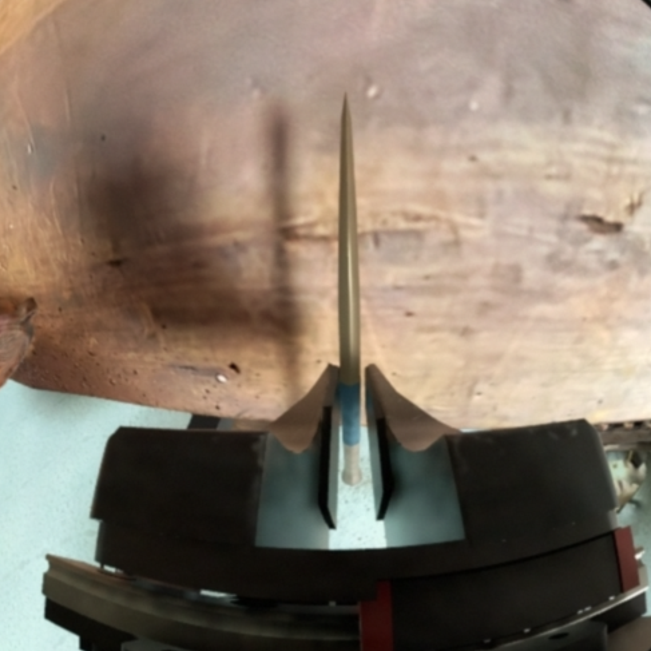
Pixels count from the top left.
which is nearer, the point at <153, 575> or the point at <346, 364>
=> point at <153, 575>
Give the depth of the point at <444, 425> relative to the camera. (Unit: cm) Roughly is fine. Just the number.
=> 7
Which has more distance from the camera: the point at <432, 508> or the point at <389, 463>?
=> point at <389, 463>
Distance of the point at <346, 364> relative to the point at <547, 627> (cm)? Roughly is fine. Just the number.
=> 12
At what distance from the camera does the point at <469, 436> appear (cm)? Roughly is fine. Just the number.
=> 3
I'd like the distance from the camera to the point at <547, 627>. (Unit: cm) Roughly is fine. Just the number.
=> 2
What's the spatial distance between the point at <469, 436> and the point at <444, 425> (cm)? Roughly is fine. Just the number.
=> 5
